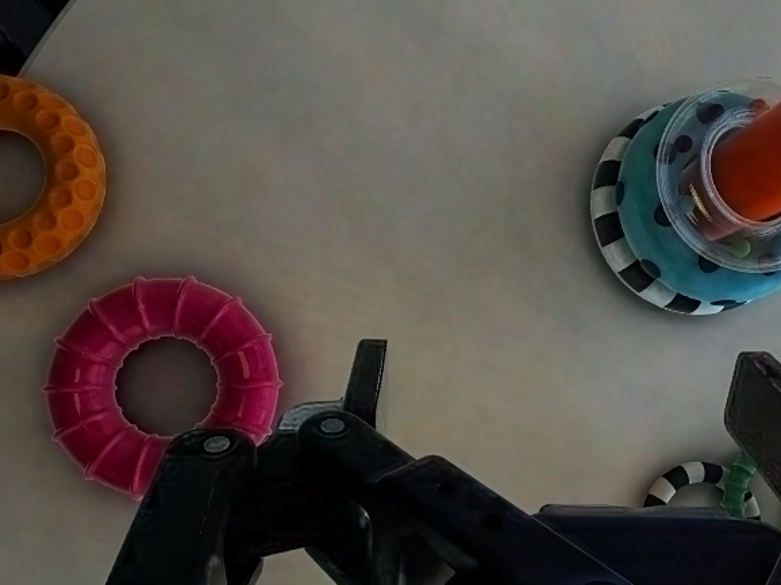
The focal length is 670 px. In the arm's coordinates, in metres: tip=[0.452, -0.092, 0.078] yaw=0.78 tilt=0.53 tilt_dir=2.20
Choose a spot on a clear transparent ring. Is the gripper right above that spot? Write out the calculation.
Clear transparent ring: at (754, 239)
Where the gripper would land: (468, 372)
Offset right in the image ≈ 0.103 m
Offset up in the image ≈ 0.053 m
Image right, in the arm's axes = (cos(yaw), sin(yaw)) = (cos(0.78), sin(0.78)) = (0.711, 0.703)
Image up, in the arm's axes = (-sin(yaw), cos(yaw)) = (-0.703, 0.711)
Move = offset right × image right + offset up × image up = 0.103 × (0.711, 0.703) + 0.053 × (-0.703, 0.711) = (0.036, 0.110) m
New position = tip + move = (0.452, -0.092) + (0.036, 0.110) = (0.488, 0.018) m
Distance to move = √(0.036² + 0.110²) = 0.116 m
Lined up (within 0.02 m)? 0.116 ≥ 0.02, so no
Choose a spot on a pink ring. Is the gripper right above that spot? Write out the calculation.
Pink ring: at (245, 393)
Where the gripper would land: (468, 372)
Offset right in the image ≈ -0.098 m
Offset up in the image ≈ -0.013 m
Image right, in the arm's axes = (cos(yaw), sin(yaw)) = (cos(0.78), sin(0.78)) = (0.711, 0.703)
Image up, in the arm's axes = (-sin(yaw), cos(yaw)) = (-0.703, 0.711)
Move = offset right × image right + offset up × image up = -0.098 × (0.711, 0.703) + (-0.013) × (-0.703, 0.711) = (-0.061, -0.078) m
New position = tip + move = (0.452, -0.092) + (-0.061, -0.078) = (0.391, -0.170) m
Distance to move = √((-0.061)² + (-0.078)²) = 0.099 m
Lined up (within 0.02 m)? 0.099 ≥ 0.02, so no
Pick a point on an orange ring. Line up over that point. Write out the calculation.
Orange ring: at (58, 145)
Where the gripper would land: (468, 372)
Offset right in the image ≈ -0.179 m
Offset up in the image ≈ 0.090 m
Image right, in the arm's axes = (cos(yaw), sin(yaw)) = (cos(0.78), sin(0.78)) = (0.711, 0.703)
Image up, in the arm's axes = (-sin(yaw), cos(yaw)) = (-0.703, 0.711)
Move = offset right × image right + offset up × image up = -0.179 × (0.711, 0.703) + 0.090 × (-0.703, 0.711) = (-0.191, -0.062) m
New position = tip + move = (0.452, -0.092) + (-0.191, -0.062) = (0.261, -0.154) m
Distance to move = √((-0.191)² + (-0.062)²) = 0.201 m
Lined up before the move (within 0.02 m)? 0.201 ≥ 0.02, so no
